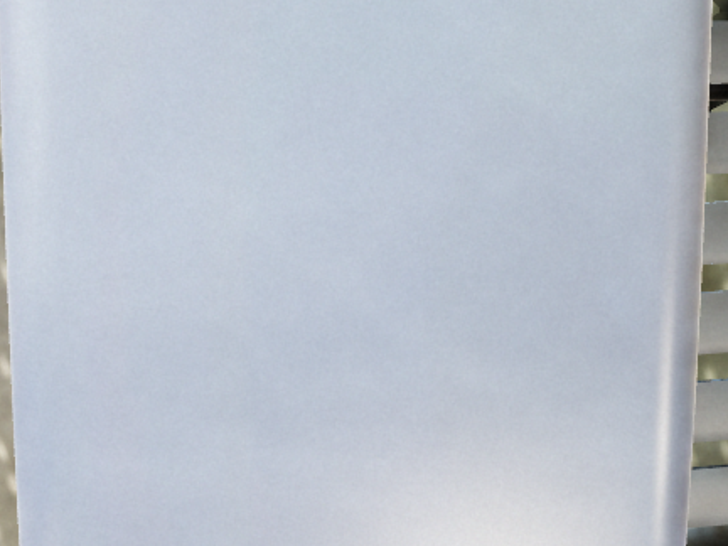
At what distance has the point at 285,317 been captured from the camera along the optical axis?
0.299 ft

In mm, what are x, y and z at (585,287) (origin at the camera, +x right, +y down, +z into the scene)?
(16, 1, 93)

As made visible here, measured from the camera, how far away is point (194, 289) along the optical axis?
0.09 metres

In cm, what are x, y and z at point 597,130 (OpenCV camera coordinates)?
(1.6, -1.0, 9.2)

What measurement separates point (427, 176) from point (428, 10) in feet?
0.04

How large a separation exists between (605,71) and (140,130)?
0.106ft

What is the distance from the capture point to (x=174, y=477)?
9.3 cm

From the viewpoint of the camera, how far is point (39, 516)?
9.4cm

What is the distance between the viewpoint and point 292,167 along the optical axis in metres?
0.09

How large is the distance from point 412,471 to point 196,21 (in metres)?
0.04

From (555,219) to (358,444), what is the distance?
21 mm

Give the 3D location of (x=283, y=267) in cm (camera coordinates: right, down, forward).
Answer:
(-0.6, 0.0, 9.0)

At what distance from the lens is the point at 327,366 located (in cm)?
9.2

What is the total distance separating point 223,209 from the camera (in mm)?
90

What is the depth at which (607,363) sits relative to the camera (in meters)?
0.09

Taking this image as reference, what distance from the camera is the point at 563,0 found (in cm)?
9.0
